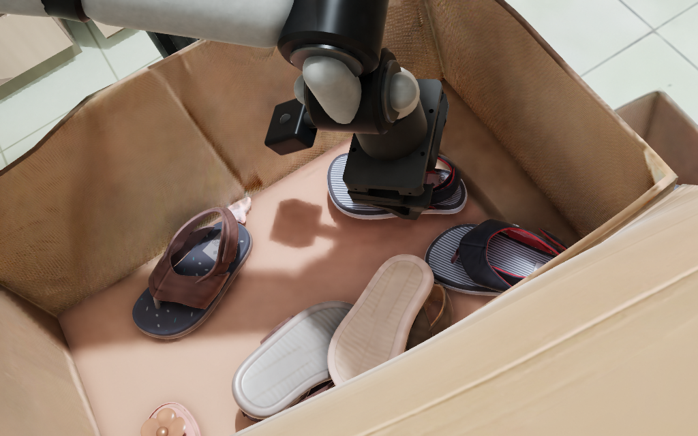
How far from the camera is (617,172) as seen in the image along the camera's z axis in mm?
535

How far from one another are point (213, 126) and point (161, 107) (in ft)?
0.187

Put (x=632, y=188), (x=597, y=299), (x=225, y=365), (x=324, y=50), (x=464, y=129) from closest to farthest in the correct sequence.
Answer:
1. (x=597, y=299)
2. (x=324, y=50)
3. (x=632, y=188)
4. (x=225, y=365)
5. (x=464, y=129)

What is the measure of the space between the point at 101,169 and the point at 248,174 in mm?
149

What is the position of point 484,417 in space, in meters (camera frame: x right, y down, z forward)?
(0.052, 0.077, 0.298)

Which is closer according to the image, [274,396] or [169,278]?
[274,396]

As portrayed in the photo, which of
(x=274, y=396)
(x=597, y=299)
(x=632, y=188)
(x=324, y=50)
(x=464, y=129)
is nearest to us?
(x=597, y=299)

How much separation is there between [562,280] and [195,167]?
40.7 cm

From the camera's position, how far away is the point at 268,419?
0.405m

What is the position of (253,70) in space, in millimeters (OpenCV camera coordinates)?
(-81, -124, 648)

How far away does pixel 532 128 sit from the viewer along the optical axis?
2.118ft

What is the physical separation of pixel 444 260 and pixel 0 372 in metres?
0.374

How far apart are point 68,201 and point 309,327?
23.0cm

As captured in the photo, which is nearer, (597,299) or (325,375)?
(597,299)

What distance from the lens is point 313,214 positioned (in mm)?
752

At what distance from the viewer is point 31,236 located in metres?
0.657

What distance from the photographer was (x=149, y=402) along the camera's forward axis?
699 mm

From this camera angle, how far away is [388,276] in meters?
0.659

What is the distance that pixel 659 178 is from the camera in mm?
483

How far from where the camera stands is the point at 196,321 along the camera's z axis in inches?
28.14

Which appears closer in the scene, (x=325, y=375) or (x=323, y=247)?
(x=325, y=375)

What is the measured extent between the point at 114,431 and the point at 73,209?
0.205 metres

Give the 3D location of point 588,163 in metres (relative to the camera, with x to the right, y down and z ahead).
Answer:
(0.179, -0.041, 0.572)
